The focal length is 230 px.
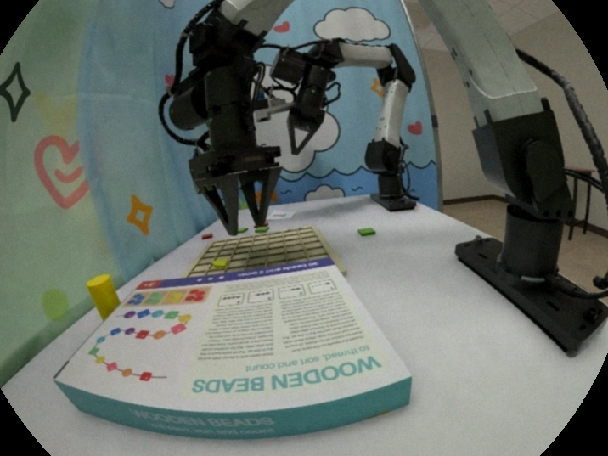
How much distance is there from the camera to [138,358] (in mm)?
103

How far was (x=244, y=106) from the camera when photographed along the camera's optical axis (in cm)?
24.3

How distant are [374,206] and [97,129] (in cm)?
62.4

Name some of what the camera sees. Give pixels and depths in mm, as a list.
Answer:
- colourful game box [293, 322]: 141 mm

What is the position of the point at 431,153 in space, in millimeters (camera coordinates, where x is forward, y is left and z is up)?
(727, -463, 265)

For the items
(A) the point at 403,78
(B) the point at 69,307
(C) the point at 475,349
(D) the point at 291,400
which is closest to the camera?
(D) the point at 291,400

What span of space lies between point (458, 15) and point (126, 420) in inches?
14.15

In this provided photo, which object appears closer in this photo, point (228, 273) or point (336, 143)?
point (228, 273)

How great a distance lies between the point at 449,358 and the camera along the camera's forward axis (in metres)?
0.117

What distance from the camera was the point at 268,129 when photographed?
719mm

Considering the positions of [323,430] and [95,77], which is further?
[95,77]

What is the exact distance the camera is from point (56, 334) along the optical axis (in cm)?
14.6

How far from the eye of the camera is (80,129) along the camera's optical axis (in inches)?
8.54

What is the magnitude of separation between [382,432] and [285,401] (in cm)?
5.6

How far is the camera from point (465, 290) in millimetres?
182

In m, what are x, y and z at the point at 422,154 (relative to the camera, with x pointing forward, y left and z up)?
(0.726, -0.421, 0.258)

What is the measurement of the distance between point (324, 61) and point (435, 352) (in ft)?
1.728

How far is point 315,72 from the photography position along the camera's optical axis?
16.35 inches
